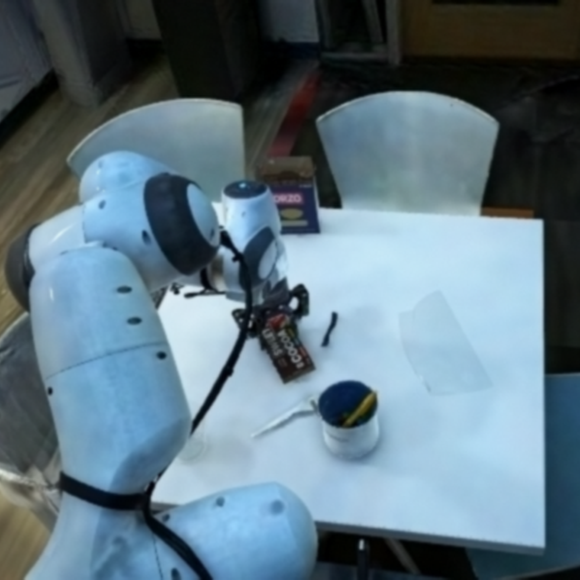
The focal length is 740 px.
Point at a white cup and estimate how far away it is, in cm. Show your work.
Pixel: (353, 395)
Opposite edges: (336, 383), (364, 453)
Size in the image = sqrt((364 - 336)^2 + (453 - 383)^2) = 75 px
Real size ≈ 12.4 cm
Depth = focal length * real size / size in the image = 740 * 12.4 / 75 = 122.3 cm
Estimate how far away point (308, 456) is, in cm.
122.1
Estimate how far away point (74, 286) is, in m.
0.621
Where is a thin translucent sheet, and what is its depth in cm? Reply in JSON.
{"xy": [457, 373], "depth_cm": 132.5}
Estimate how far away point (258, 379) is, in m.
1.342
